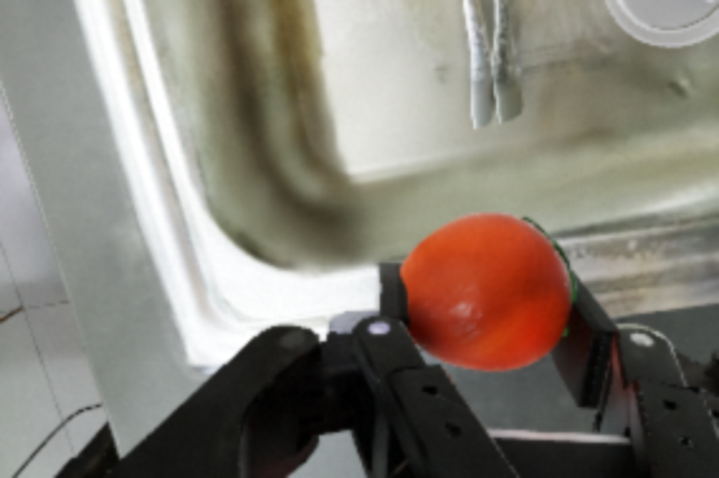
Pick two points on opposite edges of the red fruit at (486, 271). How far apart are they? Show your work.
Actual size ≈ 4.1 cm
Opposite edges: (477, 212), (503, 368)
Size in pixels = √((503 - 477)² + (368 - 212)²) = 158 px
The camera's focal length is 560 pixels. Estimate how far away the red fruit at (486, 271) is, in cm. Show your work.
Depth = focal length · actual size / size in pixels = 560 · 4.1 / 158 = 14.5 cm
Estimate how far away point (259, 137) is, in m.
0.344
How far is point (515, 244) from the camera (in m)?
0.137
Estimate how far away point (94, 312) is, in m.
0.274
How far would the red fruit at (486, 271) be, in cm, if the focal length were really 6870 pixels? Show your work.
Depth = focal length · actual size / size in pixels = 6870 · 4.1 / 158 = 178.3 cm
